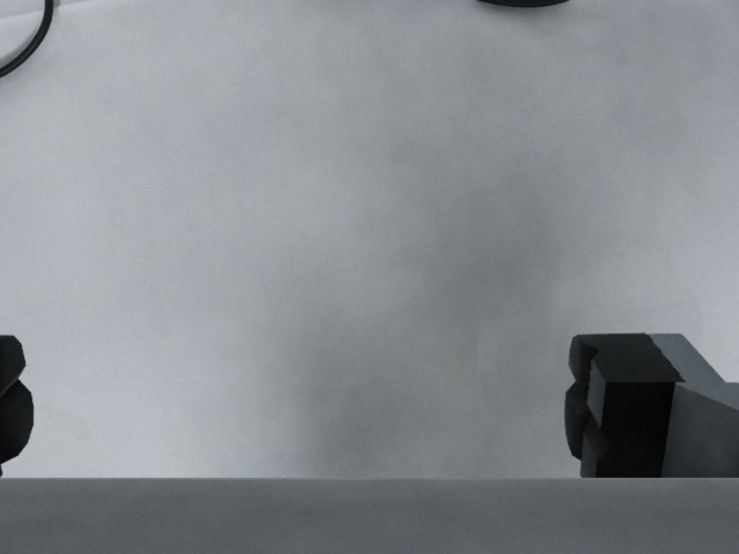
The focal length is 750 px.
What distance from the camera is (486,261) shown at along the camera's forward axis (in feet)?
2.017

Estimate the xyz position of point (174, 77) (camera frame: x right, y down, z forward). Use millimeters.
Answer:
(-166, -170, 643)

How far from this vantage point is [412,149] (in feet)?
2.079

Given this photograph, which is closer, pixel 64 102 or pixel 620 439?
pixel 620 439

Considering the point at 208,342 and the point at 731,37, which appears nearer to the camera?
the point at 208,342

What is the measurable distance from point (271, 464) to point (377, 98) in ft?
1.037

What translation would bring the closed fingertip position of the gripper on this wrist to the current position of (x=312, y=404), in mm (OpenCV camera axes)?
(-34, 86, 478)

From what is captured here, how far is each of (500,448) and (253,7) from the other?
1.413 ft

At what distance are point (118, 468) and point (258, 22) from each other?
389 millimetres

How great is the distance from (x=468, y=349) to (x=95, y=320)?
299 mm

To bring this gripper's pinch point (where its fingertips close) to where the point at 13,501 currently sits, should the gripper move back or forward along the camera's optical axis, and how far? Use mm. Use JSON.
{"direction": "back", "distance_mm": 57}

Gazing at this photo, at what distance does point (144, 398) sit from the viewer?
58.7 cm

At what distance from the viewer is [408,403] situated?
59.0cm

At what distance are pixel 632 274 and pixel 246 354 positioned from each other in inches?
12.71

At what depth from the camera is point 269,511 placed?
0.169ft

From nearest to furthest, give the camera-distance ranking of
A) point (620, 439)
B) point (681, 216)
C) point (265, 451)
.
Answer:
point (620, 439), point (265, 451), point (681, 216)

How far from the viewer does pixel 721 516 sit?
5.0cm

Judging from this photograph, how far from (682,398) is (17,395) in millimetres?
90

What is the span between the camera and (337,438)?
58.4 centimetres

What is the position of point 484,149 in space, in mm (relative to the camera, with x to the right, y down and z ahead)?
(98, -109, 635)

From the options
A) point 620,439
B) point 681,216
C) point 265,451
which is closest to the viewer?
point 620,439

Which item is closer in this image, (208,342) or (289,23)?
(208,342)

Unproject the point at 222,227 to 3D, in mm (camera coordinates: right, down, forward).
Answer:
(-121, -40, 617)

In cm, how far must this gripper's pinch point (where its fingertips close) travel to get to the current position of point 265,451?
49.1

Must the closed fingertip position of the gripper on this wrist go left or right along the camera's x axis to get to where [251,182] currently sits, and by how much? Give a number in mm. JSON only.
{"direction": "left", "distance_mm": 88}

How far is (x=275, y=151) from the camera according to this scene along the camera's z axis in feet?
2.071

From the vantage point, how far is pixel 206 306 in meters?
0.603
